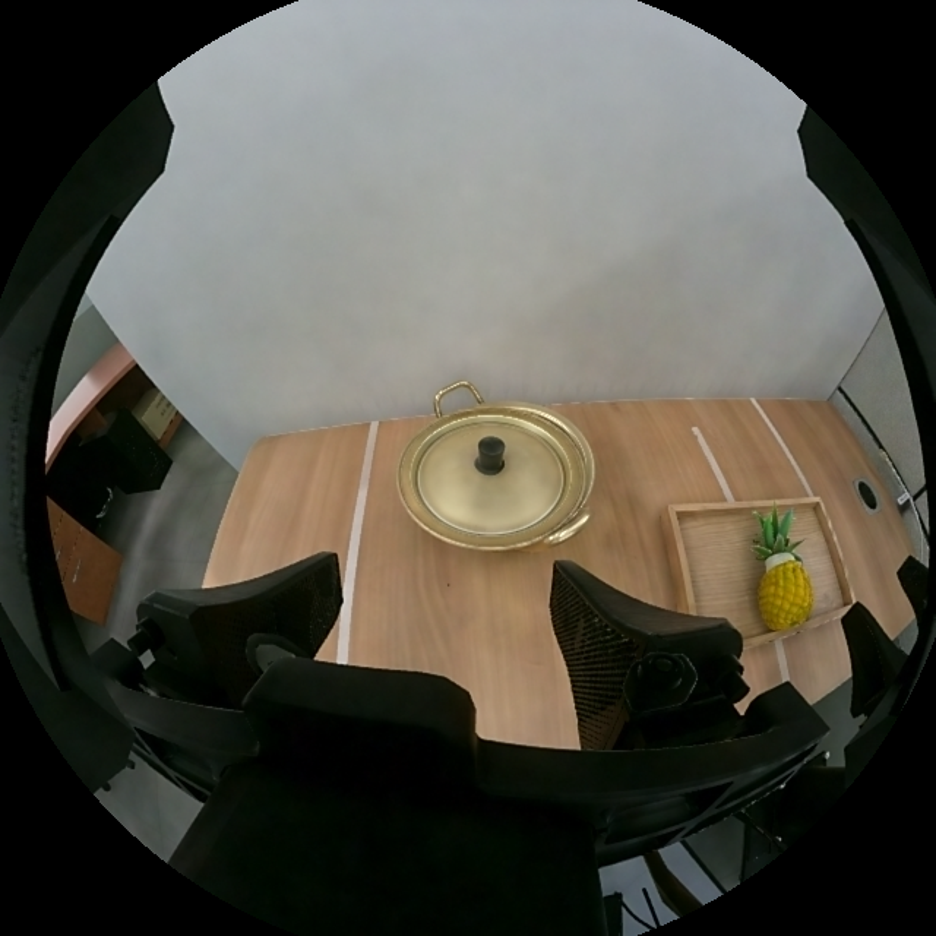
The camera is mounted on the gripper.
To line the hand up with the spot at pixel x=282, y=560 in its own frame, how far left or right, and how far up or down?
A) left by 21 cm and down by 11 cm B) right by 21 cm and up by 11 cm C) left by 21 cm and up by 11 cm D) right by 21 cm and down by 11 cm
A
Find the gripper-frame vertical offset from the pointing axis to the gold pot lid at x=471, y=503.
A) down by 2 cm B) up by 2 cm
A
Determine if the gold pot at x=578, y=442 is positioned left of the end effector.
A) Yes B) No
B
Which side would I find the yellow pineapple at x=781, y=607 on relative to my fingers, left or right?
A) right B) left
A
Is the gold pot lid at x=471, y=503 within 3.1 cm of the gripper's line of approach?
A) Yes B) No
A
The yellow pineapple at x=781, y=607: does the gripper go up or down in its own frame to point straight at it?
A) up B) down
B
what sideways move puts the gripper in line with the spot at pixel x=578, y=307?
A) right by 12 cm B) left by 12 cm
A
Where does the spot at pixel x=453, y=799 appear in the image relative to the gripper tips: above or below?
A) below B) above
A
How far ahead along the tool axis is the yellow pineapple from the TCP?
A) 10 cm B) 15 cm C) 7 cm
C
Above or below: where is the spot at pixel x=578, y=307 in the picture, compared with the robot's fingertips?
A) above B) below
A
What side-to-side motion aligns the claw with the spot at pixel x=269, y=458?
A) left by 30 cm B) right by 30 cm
A
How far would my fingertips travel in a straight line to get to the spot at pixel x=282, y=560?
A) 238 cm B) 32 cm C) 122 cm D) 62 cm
B
